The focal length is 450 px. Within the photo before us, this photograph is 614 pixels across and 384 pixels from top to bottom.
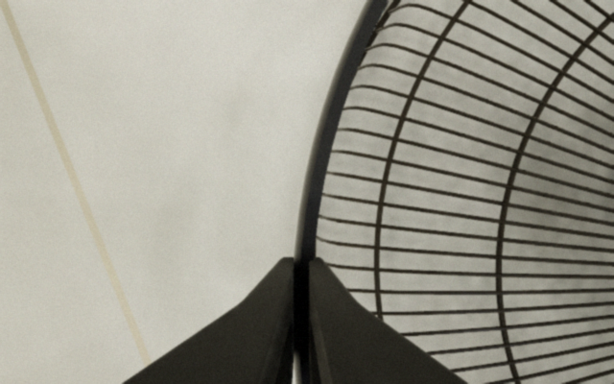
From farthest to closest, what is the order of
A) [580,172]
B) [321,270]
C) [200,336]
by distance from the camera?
1. [580,172]
2. [321,270]
3. [200,336]

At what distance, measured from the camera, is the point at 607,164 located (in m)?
0.13

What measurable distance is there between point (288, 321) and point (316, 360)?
15mm

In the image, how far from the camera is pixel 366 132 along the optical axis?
150 mm

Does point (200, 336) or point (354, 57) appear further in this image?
point (354, 57)

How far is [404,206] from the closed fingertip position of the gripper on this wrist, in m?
0.05

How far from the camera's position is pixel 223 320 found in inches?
2.69

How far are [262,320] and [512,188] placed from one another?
0.319 feet

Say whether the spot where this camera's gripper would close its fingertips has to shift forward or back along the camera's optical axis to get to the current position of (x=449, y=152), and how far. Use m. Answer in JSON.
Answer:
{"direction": "forward", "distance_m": 0.026}

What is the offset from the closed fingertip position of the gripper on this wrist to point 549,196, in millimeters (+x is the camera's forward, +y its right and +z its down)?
(19, 73, -20)

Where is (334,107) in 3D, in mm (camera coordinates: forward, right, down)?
(105, 6, -20)

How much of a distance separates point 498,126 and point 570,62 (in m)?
0.03

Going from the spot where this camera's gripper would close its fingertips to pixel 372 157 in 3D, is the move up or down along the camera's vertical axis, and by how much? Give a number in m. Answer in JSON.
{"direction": "up", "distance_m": 0.033}

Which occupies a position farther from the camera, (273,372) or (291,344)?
(291,344)

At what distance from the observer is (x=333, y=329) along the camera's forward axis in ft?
0.21

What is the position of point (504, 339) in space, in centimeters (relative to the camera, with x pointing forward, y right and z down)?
(13.6, 6.0, 4.5)

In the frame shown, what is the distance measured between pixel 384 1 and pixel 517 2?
2.40 inches

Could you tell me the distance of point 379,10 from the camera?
0.10m

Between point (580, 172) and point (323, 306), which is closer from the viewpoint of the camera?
point (323, 306)

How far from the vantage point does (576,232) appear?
130 millimetres

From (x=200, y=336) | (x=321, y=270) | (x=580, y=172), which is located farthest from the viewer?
(x=580, y=172)

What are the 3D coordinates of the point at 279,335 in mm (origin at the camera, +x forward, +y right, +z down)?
(72, -4, 23)

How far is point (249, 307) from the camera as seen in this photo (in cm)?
7.4

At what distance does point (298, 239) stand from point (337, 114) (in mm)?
31

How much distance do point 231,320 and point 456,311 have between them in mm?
92

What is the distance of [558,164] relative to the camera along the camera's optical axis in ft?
0.43

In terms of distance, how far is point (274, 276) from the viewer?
91mm
